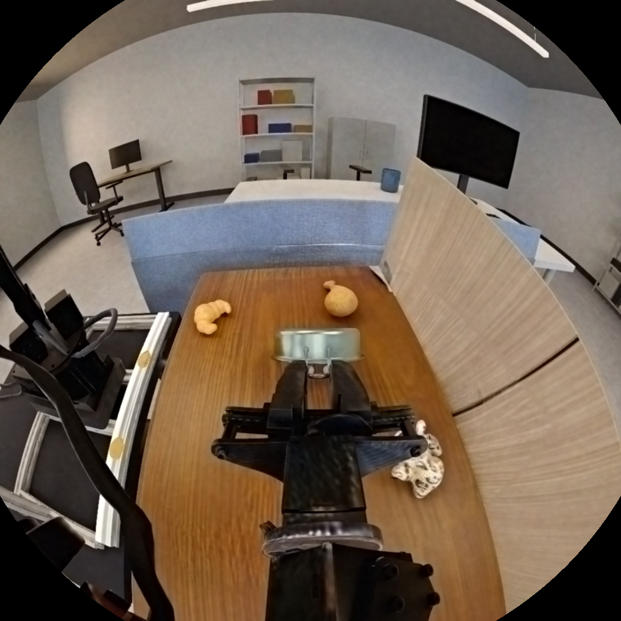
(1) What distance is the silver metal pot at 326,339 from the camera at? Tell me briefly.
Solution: Around 8.6 in.
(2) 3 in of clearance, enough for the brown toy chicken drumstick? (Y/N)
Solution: Y.
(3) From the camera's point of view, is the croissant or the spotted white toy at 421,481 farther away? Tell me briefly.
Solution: It would be the croissant.
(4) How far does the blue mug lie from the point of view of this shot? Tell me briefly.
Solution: The camera is 34.3 in from the blue mug.
